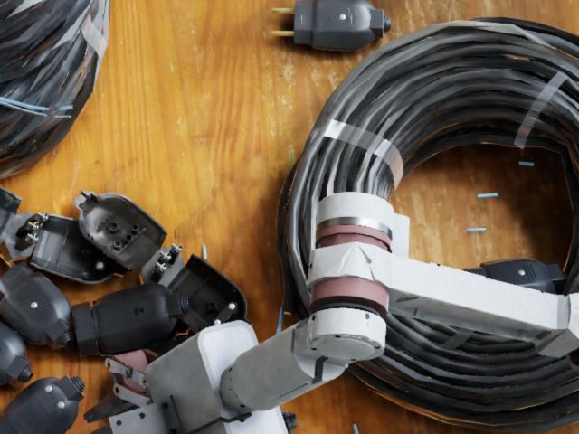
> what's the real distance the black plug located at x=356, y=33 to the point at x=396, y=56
about 0.08 m
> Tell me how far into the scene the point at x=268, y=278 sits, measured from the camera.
about 1.58 m
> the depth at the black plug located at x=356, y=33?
about 1.61 m
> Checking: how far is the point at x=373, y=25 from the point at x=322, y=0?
about 0.05 m
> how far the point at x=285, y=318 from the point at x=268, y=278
about 0.03 m
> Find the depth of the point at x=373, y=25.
about 1.61 m
